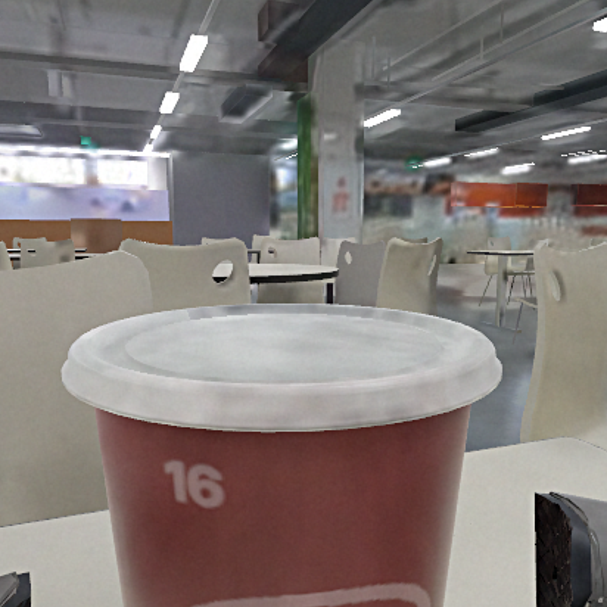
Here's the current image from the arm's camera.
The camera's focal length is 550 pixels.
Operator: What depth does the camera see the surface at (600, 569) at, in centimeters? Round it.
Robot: 7 cm
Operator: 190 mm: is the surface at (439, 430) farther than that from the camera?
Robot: no
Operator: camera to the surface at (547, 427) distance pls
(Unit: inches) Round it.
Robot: 46 in
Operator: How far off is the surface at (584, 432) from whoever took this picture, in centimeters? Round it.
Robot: 124 cm
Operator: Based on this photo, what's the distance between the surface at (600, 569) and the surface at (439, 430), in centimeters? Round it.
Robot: 3 cm
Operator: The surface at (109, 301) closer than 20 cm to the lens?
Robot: no
